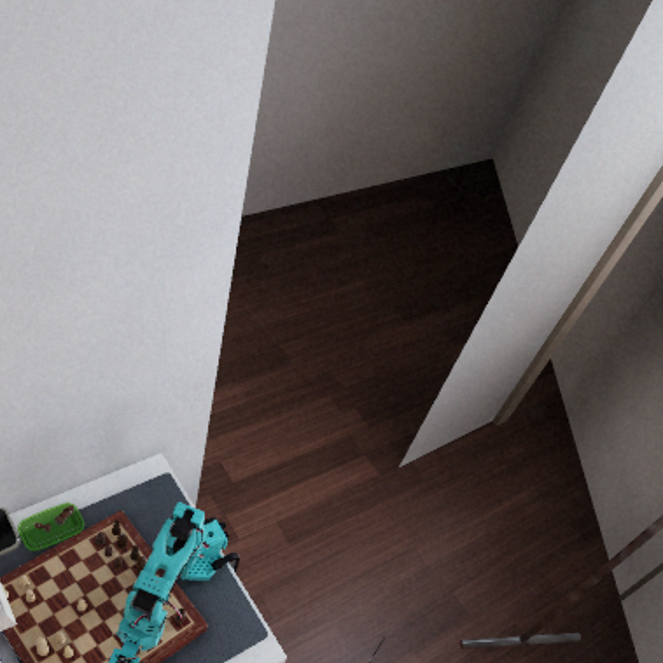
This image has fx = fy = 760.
> Camera distance of the phone located at (x=0, y=534), in cm? Number only.
103.7
> What is the distance between the camera and the surface at (x=648, y=328), in cm? Number only.
251.6
> What's the camera's distance to the surface at (x=49, y=436), in cm? Number only.
132.8
> How far does the surface at (x=175, y=251) lie from the point of view of this shot, in cm? Number only.
118.3
> Does the surface at (x=198, y=179) fall at a range of less than 180 centimeters from the camera? True or false?
true
> How far apart, point to point, are the surface at (x=198, y=179) and the phone located at (x=0, y=534), in cm? Number only.
57.0
